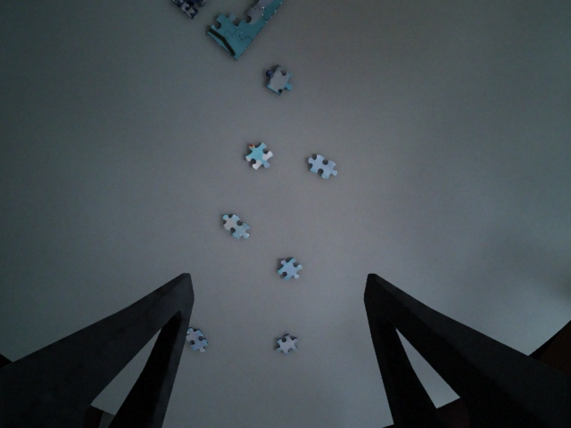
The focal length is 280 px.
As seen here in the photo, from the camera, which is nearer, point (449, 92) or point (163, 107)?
point (163, 107)

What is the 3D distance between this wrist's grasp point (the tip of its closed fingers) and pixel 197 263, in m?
0.169

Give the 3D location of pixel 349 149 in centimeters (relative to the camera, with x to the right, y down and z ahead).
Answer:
(5.9, -6.0, 25.6)

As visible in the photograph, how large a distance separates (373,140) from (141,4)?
0.219 meters

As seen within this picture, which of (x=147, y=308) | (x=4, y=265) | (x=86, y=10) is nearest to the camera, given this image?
(x=147, y=308)

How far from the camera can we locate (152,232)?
0.830 ft

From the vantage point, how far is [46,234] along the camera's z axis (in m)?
0.244

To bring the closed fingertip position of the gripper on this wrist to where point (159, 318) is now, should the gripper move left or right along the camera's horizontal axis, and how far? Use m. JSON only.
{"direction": "left", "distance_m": 0.036}

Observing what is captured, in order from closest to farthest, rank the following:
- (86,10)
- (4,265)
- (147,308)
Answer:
(147,308)
(86,10)
(4,265)

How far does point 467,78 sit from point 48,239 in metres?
0.403

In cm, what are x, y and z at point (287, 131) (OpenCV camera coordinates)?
(0.2, -7.3, 24.7)

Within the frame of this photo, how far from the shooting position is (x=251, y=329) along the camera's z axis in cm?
28.4

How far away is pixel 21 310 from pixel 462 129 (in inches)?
17.49

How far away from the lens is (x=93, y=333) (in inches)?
2.56

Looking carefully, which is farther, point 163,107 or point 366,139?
point 366,139

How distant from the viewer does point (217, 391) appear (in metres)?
0.295

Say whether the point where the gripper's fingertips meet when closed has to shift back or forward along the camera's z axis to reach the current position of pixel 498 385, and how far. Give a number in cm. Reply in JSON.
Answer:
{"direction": "back", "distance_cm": 6.7}

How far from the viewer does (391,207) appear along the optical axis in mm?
272

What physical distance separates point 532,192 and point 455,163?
0.306ft

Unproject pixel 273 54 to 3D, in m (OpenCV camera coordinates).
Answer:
(-0.010, -0.133, 0.233)

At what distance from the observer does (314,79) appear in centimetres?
24.0

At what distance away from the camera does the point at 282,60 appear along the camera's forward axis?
23.4 cm

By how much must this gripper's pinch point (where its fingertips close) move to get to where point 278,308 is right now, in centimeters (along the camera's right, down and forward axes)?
(-0.4, 6.6, 16.6)

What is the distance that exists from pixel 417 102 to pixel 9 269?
1.298 ft

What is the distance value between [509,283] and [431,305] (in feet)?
0.302

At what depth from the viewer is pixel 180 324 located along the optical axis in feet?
0.333

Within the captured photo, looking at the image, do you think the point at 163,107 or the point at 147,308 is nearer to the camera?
the point at 147,308
